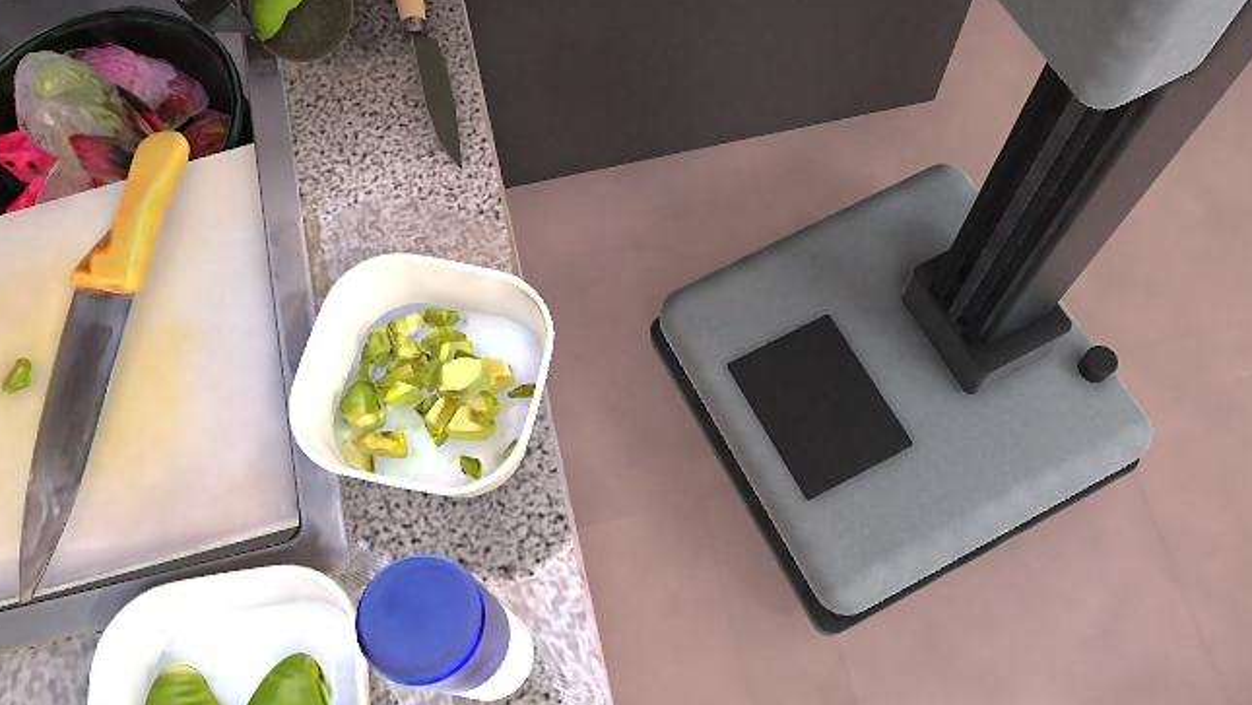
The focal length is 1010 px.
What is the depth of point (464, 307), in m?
0.61
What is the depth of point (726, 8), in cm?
133.7
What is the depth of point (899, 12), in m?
1.42
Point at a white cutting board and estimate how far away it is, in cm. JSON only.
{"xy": [187, 412], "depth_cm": 60.9}
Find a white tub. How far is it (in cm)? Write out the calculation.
Location: (321, 426)
Edges: (395, 485), (445, 260)
Apparent size = √((445 - 395)² + (485 - 260)²) = 230 px
Actual size ≈ 13.1 cm
Depth = focal length · actual size / apparent size = 1010 · 13.1 / 230 = 57.5 cm
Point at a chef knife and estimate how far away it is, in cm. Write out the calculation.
Location: (154, 187)
Edges: (19, 552), (157, 132)
Apparent size = √((157 - 19)² + (552 - 132)²) = 442 px
Actual size ≈ 27.5 cm
Depth = focal length · actual size / apparent size = 1010 · 27.5 / 442 = 62.8 cm
